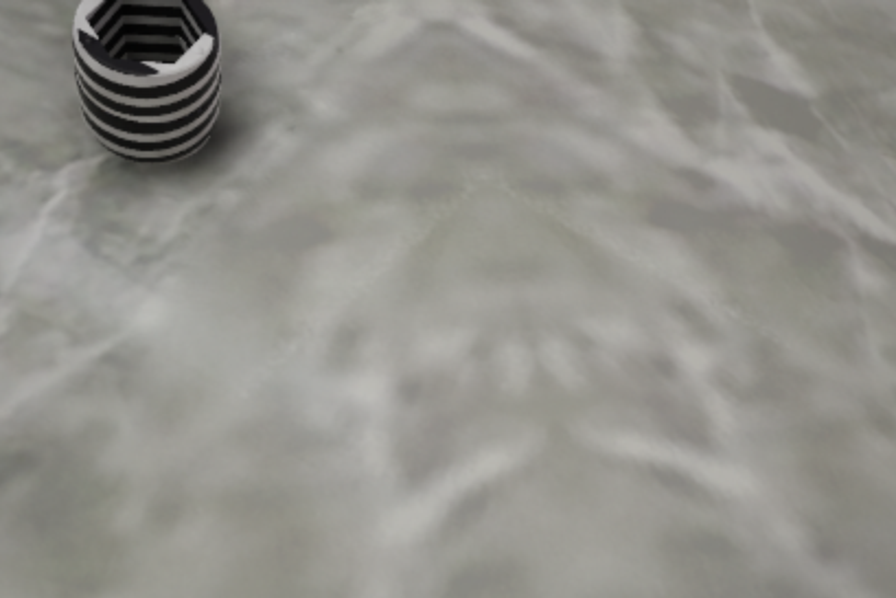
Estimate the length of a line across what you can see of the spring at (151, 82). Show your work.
Physical size ≈ 2.2 cm
Edge pixels: (76, 82), (220, 82)
Apparent size = 220 − 76 = 144 px
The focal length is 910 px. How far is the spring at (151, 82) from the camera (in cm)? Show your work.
Distance from the camera = focal length × physical size ÷ apparent size = 910 × 2.2 ÷ 144 = 13.9 cm
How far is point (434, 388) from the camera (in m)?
0.14
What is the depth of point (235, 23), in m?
0.17
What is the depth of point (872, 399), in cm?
16.1
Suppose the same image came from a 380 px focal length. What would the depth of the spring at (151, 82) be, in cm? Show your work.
Distance from the camera = focal length × physical size ÷ apparent size = 380 × 2.2 ÷ 144 = 5.8 cm
